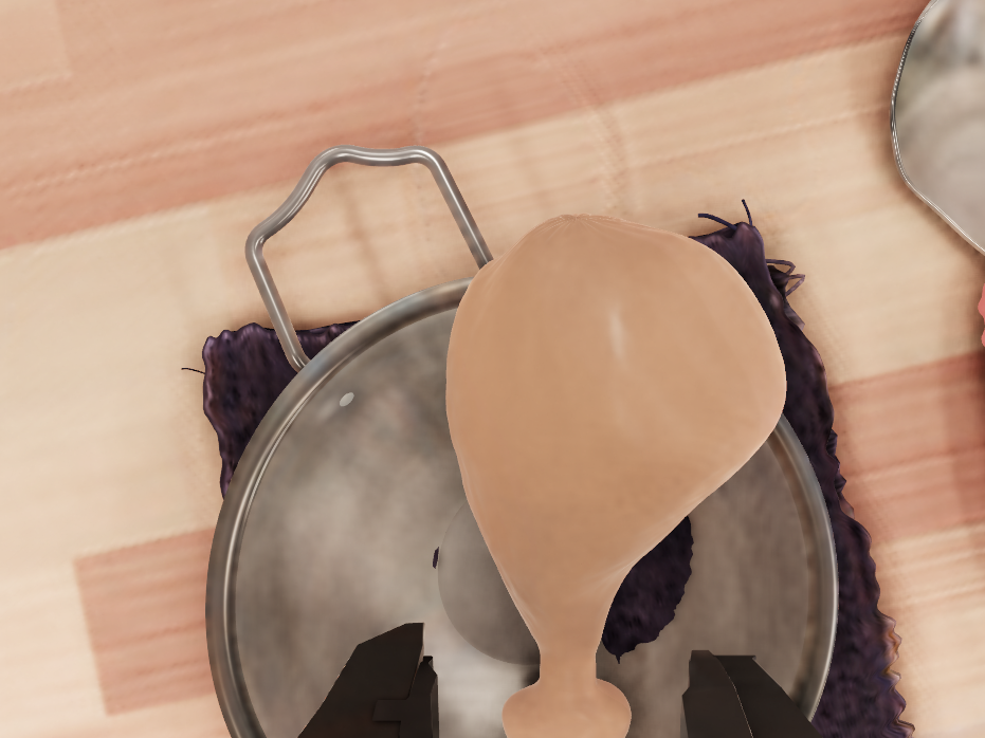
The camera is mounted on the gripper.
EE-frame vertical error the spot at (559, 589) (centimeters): up by 1.4
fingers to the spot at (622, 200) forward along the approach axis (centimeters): 7.8
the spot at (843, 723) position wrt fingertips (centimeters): right by 4.9; down by 2.3; forward by 3.4
